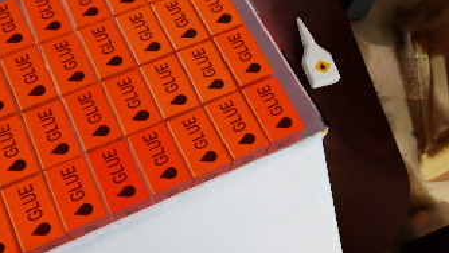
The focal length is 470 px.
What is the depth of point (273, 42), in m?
0.292
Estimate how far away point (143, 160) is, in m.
0.264
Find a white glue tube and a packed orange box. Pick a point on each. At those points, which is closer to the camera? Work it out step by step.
White glue tube: at (313, 67), depth ≈ 51.9 cm
Packed orange box: at (54, 19), depth ≈ 29.3 cm
Depths: 29.3 < 51.9
Closer to the camera: packed orange box
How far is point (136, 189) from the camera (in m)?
0.258
